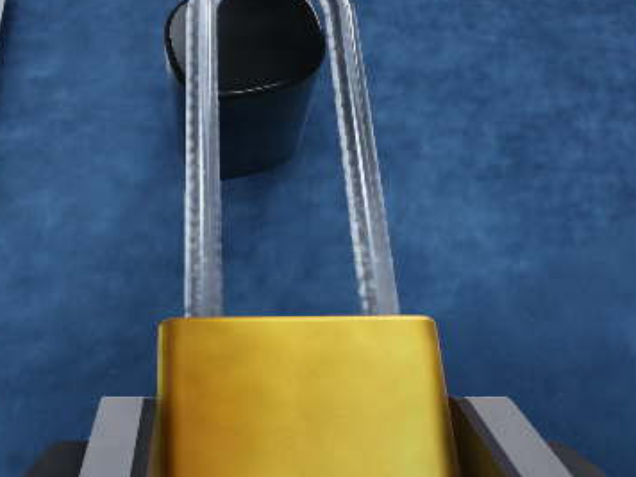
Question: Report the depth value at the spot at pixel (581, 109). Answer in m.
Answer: About 0.22 m

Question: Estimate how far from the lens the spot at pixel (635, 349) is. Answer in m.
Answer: About 0.20 m

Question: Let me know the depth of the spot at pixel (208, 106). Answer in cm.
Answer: About 10 cm

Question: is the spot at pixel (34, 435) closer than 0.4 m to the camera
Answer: Yes

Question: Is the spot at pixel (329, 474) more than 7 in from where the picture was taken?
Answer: No

